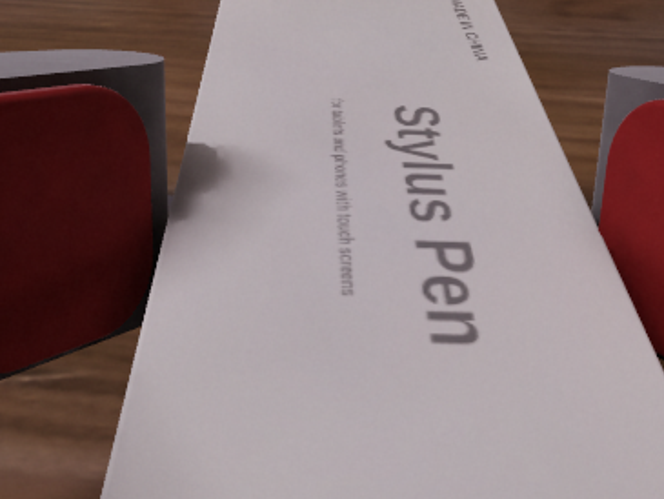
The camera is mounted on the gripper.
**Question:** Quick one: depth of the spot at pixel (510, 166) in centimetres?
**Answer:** 14.3 cm

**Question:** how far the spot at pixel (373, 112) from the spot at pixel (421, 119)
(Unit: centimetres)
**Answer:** 0.8 cm

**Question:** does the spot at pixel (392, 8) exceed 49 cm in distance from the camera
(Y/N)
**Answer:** N

